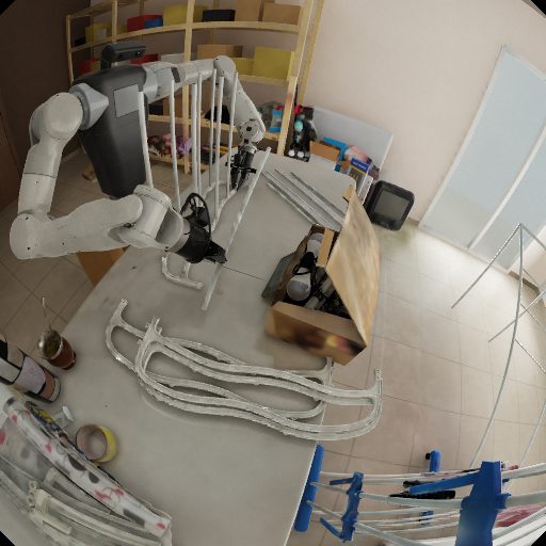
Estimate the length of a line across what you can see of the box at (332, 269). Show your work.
Actual size ~ 23.3 cm
Endpoints: (293, 254), (378, 287)
Apparent size = sqrt((378 - 293)**2 + (287 - 254)**2) = 91 px
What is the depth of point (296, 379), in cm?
54.1
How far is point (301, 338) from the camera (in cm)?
60.4
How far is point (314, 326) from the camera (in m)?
0.55
